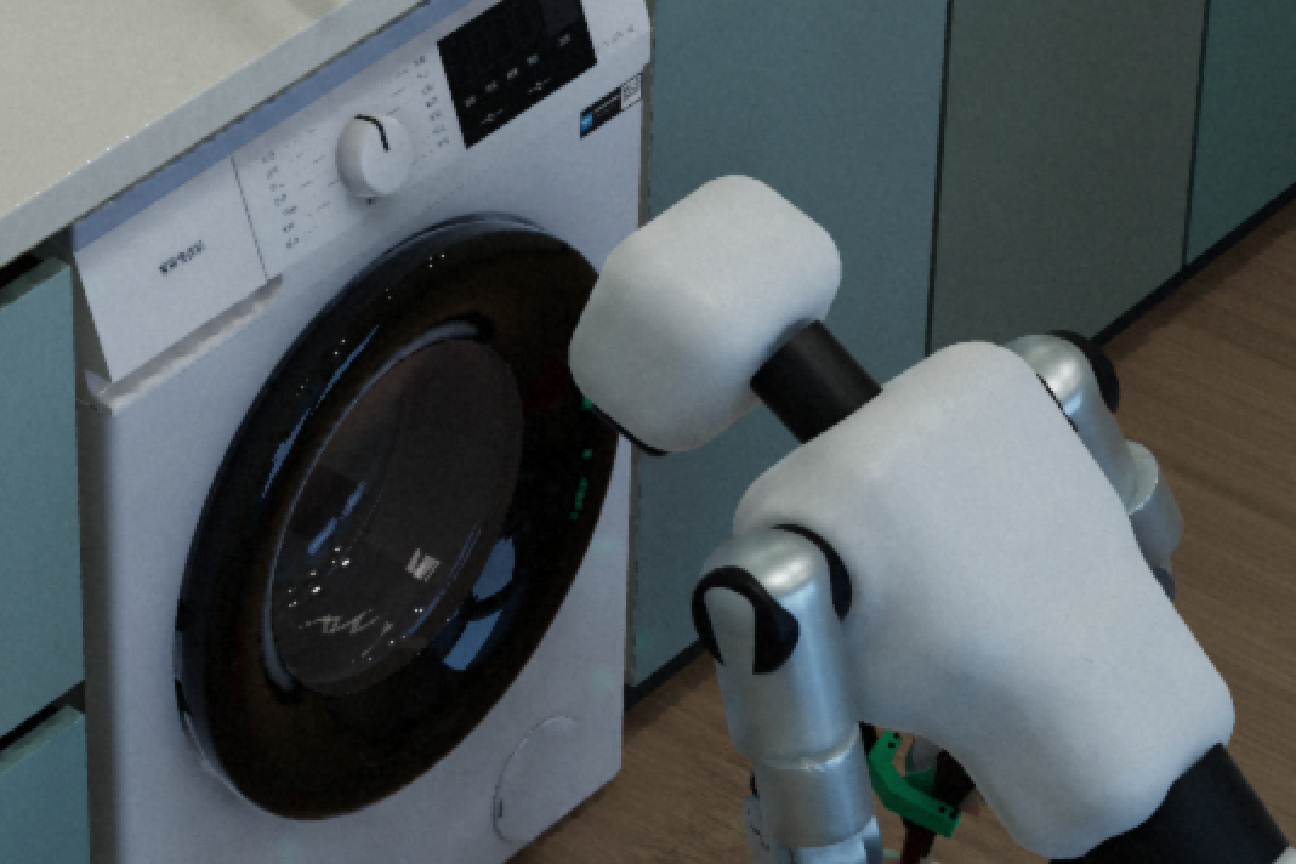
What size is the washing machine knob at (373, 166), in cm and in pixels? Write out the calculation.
True size ≈ 5.8 cm
Edges: (373, 114), (373, 196)
Size in pixels = 196 − 114 = 82 px
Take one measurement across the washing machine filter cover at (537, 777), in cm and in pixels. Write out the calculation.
True size ≈ 10.9 cm
Edges: (506, 841), (567, 718)
Size in pixels = √((567 − 506)² + (841 − 718)²) = 137 px
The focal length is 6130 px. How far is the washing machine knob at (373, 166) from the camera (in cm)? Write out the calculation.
Distance = focal length × true size / size in pixels = 6130 × 5.8 / 82 = 433.6 cm
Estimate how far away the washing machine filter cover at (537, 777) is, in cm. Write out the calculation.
Distance = focal length × true size / size in pixels = 6130 × 10.9 / 137 = 487.7 cm
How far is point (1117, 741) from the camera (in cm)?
412.2
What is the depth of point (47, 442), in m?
4.201
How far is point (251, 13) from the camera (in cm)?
423.9
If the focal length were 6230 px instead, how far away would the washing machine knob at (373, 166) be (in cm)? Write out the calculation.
Distance = focal length × true size / size in pixels = 6230 × 5.8 / 82 = 440.7 cm
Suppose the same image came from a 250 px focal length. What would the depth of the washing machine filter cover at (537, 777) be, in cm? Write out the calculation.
Distance = focal length × true size / size in pixels = 250 × 10.9 / 137 = 19.9 cm
